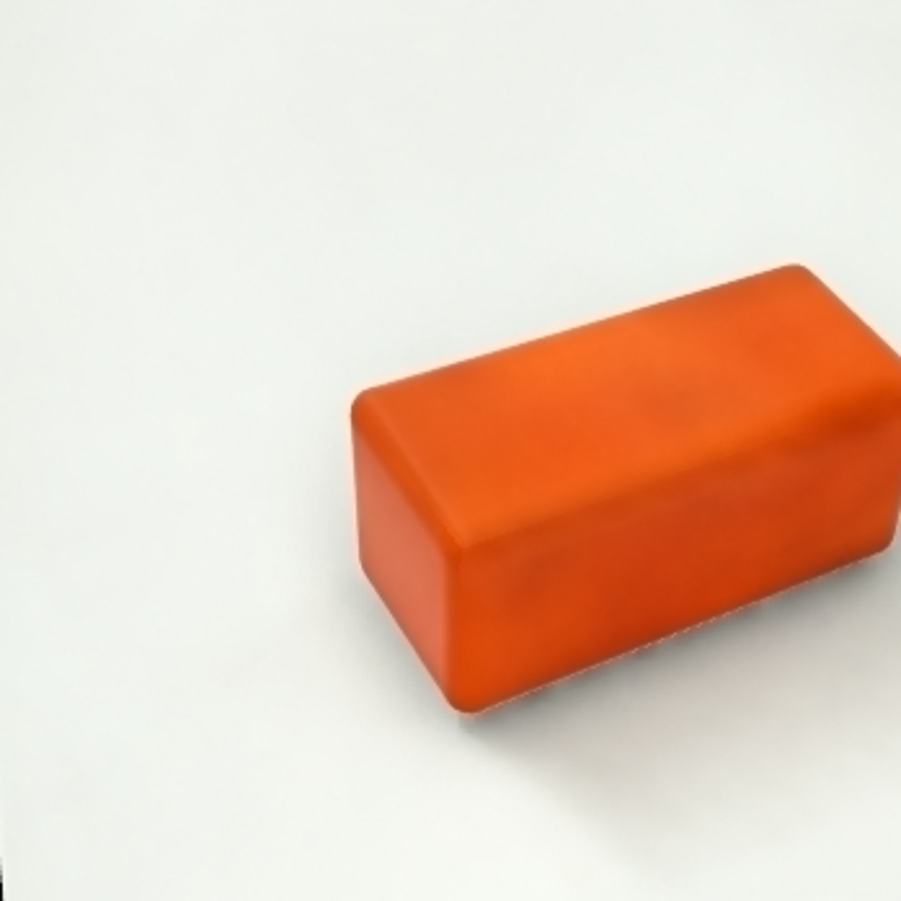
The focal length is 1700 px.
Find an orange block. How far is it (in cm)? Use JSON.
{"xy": [574, 538], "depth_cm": 18.0}
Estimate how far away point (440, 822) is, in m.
0.183
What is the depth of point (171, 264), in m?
0.249
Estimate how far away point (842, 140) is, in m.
0.292
